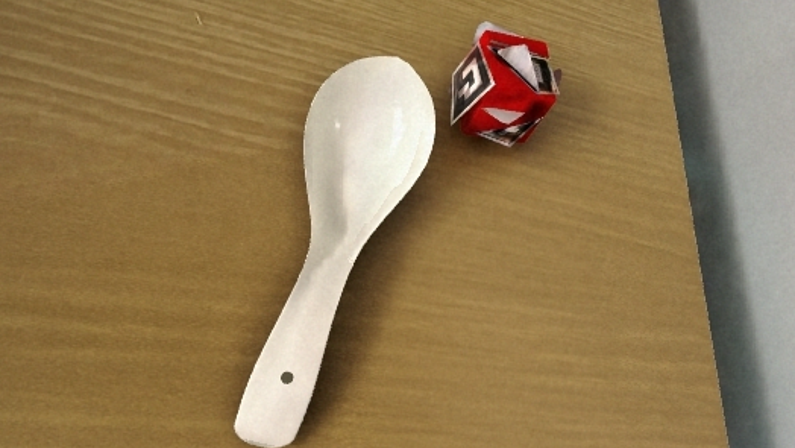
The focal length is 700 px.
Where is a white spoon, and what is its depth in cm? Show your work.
Position in the image: (349, 154)
Edges: (300, 426), (387, 56)
Span in pixels = √((387 - 300)² + (426 - 56)²) = 380 px
Physical span ≈ 13.3 cm
Distance from the camera = focal length · physical span / span in pixels = 700 · 13.3 / 380 = 24.5 cm
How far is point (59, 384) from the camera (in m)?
0.20
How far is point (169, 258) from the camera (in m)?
0.22
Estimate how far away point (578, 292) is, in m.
0.28
